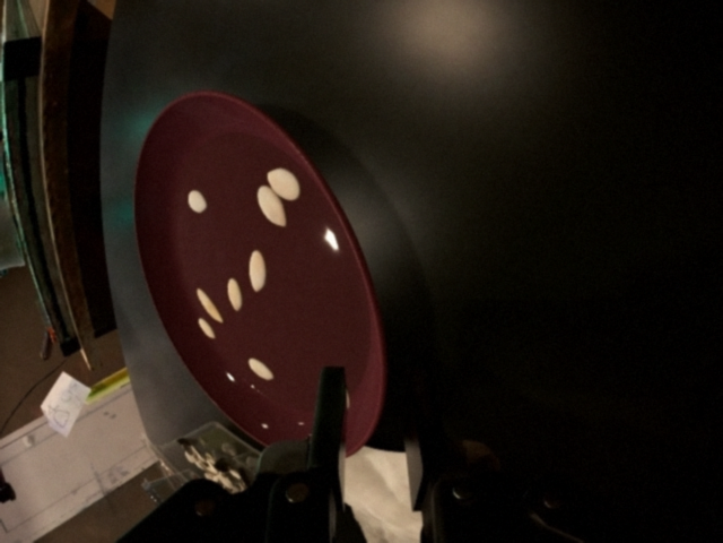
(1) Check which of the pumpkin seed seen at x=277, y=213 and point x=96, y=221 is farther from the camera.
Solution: Point x=96, y=221 lies farther out.
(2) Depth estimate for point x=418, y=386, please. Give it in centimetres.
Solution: I'd estimate 9.3 centimetres.
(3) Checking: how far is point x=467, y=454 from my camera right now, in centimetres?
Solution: It's roughly 7.4 centimetres from the lens.
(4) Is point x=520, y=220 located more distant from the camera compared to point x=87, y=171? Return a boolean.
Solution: false
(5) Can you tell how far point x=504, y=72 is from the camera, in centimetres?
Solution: I'd say 7.8 centimetres.
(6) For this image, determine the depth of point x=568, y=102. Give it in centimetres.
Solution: About 7.2 centimetres.
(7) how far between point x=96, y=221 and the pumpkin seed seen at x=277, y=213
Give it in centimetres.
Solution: Best guess: 37.8 centimetres.
